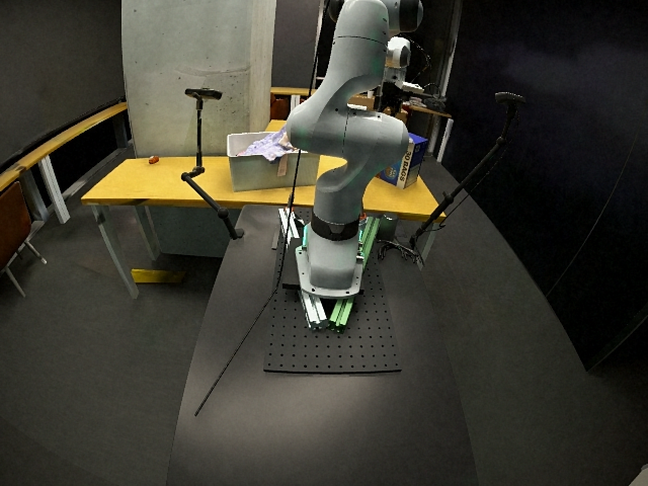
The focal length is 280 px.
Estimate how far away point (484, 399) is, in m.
1.17
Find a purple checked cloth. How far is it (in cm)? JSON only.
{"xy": [269, 146], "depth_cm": 107.4}
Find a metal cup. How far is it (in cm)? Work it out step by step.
Location: (391, 224)
Edges: (384, 239), (390, 211)
Size in the image = sqrt((390 - 384)^2 + (239 - 211)^2) = 29 px
True size: about 9.5 cm
Distance from the camera = focal length * true size / size in the image = 280 * 9.5 / 29 = 91.7 cm
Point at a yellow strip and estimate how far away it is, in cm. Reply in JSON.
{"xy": [154, 275], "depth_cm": 159.1}
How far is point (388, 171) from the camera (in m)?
1.27
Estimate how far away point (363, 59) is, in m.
0.43
